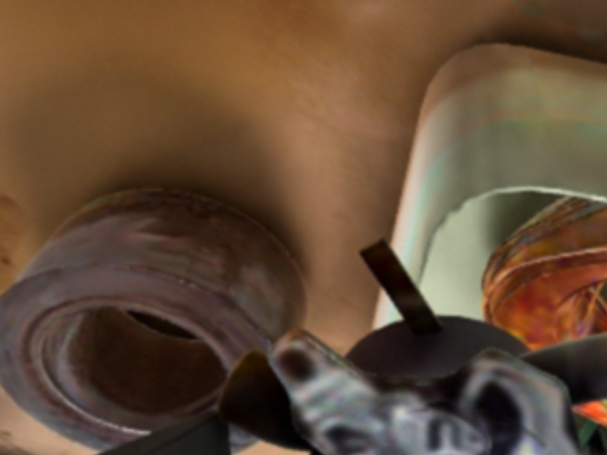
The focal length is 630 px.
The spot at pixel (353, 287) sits 21.3 cm from the camera.
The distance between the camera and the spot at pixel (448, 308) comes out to 20.8 cm.
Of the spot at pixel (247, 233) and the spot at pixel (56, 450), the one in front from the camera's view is the spot at pixel (247, 233).
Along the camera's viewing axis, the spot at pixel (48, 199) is 21.3 cm out.
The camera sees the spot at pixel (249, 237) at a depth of 19.6 cm.
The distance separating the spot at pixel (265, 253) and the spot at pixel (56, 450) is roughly 15.6 cm.
